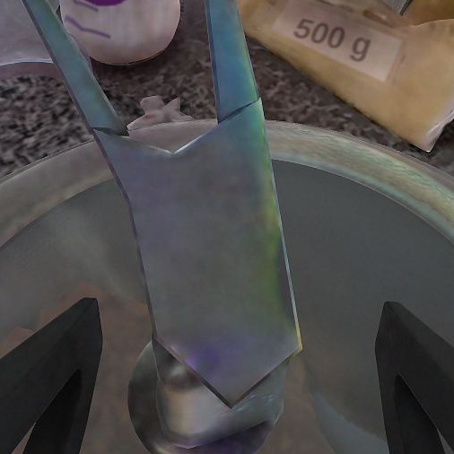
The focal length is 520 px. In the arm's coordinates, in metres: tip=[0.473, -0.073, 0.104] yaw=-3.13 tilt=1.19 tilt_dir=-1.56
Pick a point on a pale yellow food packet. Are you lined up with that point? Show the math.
Pale yellow food packet: pixel (306, 26)
Going straight down, the gripper lands at: (237, 339)
Gap right in the image: about 0.048 m
Gap up in the image: about 0.342 m
Image right, in the arm's axes = (cos(yaw), sin(yaw)) = (cos(-3.13), sin(-3.13)) = (-1.000, -0.012)
Image up, in the arm's axes = (-sin(yaw), cos(yaw)) = (0.012, -1.000)
Move = gap right * image right + gap up * image up = 0.048 * (-1.000, -0.012) + 0.342 * (0.012, -1.000) = (-0.044, -0.343) m
Goal = tip + move = (0.473, -0.073) + (-0.044, -0.343) = (0.429, -0.416) m
Distance to move = sqrt((-0.044)^2 + (-0.343)^2) = 0.346 m
Lined up (within 0.02 m)? 0.346 >= 0.02, so no
